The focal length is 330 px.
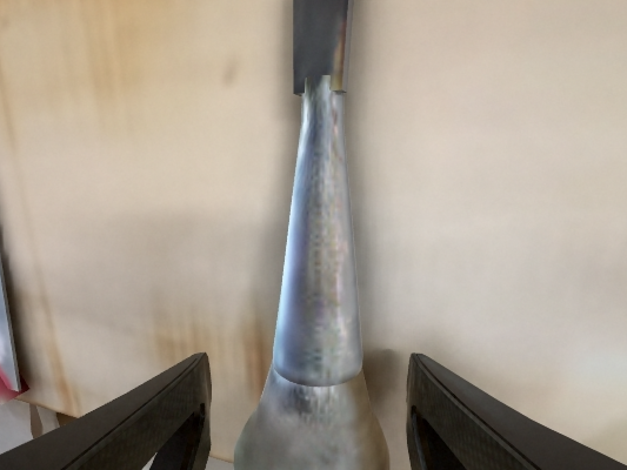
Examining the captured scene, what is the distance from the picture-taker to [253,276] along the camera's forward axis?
0.104 m

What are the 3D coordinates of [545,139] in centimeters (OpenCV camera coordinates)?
(5.1, -2.1, 7.4)

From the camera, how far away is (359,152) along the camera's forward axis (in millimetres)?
86

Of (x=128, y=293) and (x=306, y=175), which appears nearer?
(x=306, y=175)

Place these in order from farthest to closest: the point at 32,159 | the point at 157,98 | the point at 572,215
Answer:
1. the point at 32,159
2. the point at 157,98
3. the point at 572,215

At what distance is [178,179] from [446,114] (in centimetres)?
7.9

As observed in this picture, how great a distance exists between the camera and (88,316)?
0.131 metres

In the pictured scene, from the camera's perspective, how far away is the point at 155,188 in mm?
108

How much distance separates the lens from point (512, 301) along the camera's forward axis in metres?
0.083

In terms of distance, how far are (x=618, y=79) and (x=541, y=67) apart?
0.046 feet

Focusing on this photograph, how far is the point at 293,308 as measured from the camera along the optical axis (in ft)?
0.258

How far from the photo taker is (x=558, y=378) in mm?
84

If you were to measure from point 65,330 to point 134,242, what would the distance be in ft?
0.194

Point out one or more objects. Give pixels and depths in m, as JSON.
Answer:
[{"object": "chisel", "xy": [314, 400], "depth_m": 0.077}]

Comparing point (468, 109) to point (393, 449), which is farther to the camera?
point (393, 449)

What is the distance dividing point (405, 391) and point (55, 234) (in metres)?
0.136

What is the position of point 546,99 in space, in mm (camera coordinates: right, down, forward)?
(50, -29, 72)

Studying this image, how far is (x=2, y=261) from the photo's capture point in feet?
0.458
